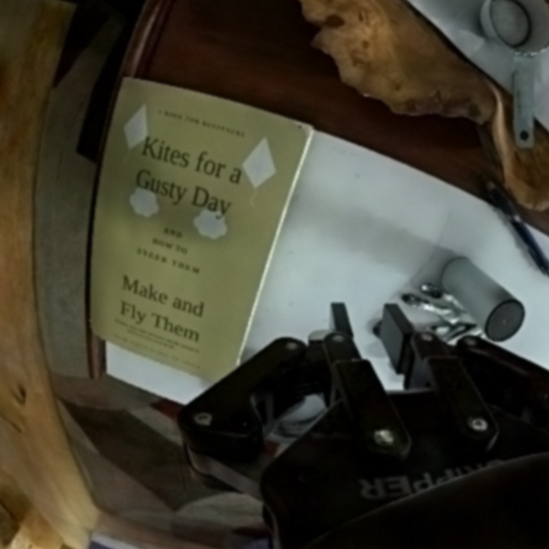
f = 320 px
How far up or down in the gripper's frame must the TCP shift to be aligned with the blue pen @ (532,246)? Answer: The TCP, moving up or down in the gripper frame to center on the blue pen @ (532,246), needs to go 0.9 inches up.
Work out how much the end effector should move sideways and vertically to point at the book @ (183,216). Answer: Move 4.4 inches to the left and 2.0 inches up to align with the book @ (183,216).
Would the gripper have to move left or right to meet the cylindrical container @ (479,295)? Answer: My answer: right.
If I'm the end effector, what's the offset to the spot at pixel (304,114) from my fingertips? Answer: It's 1.2 inches to the left, 4.7 inches up and 3.1 inches forward.
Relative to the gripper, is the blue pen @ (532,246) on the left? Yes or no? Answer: no
